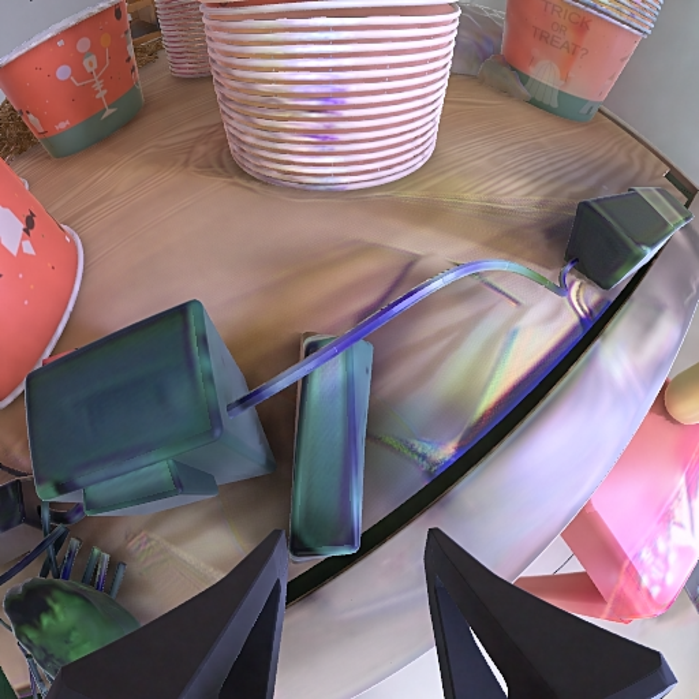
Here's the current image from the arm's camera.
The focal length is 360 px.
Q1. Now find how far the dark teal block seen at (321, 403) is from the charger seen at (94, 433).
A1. Just about 8.0 centimetres.

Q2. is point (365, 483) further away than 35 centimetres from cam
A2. No

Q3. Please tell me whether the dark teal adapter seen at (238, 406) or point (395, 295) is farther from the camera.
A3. It would be point (395, 295).

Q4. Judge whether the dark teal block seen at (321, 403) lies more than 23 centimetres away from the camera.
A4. No

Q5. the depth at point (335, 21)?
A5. Around 11.9 centimetres.

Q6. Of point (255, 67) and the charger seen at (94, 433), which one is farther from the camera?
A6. Point (255, 67) is more distant.

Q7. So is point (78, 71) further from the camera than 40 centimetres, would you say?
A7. No

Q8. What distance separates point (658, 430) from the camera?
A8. Point (658, 430) sits about 33.1 centimetres away.

